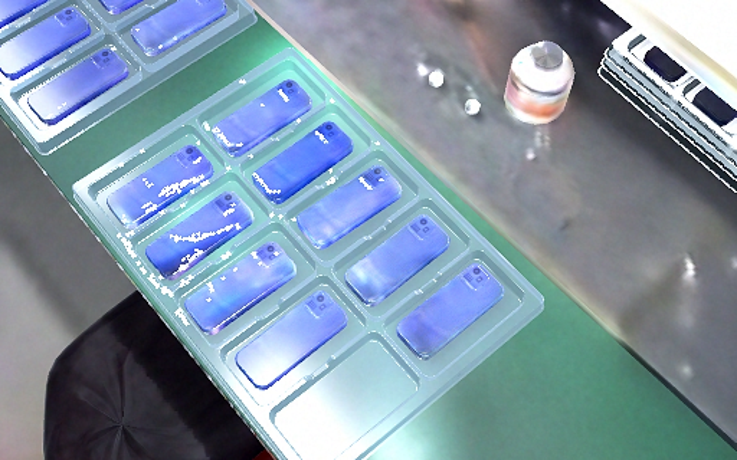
Which is more close to camera, the point at (351, 32) or the point at (720, 276)? Answer: The point at (720, 276).
Please report the distance between the lens and the point at (668, 309). I need it in metres. No need to be exact. Answer: About 1.01m.
How far off is the point at (366, 36) from whoever took this picture? I need it in metres. No need to be exact. Answer: About 1.19m.
If I'm looking through this camera, how far away is the point at (494, 63)? I need it in metres. No need to be exact. Answer: About 1.17m.
Is distance camera to the point at (157, 269) smaller than 2.4m? Answer: Yes.
Where along the depth axis is the point at (154, 245), counting from the camera? I need it in metres. No need to be exact. Answer: About 1.04m.
I'd like to know the distance between the point at (351, 32) and the point at (720, 276). I need it in metres. No need to be exact. Answer: About 0.55m.
